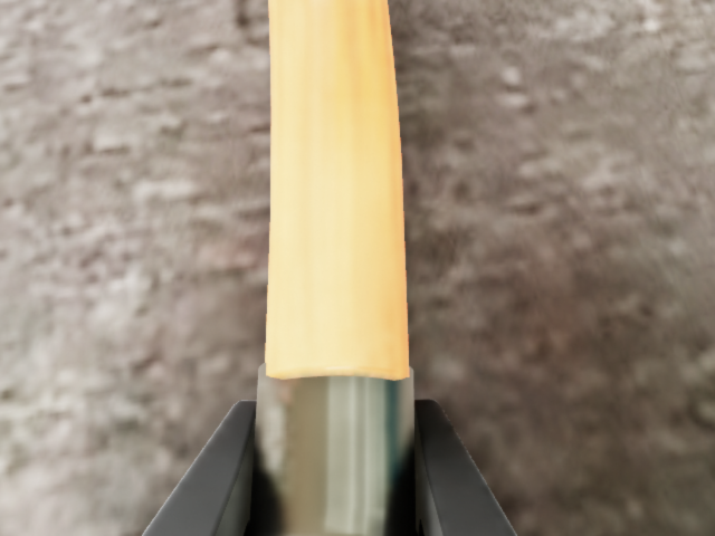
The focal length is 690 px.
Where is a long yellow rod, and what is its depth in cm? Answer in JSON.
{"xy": [351, 66], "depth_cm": 8.8}
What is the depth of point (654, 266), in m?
0.12
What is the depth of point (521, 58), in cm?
13.6
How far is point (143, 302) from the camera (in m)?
0.12
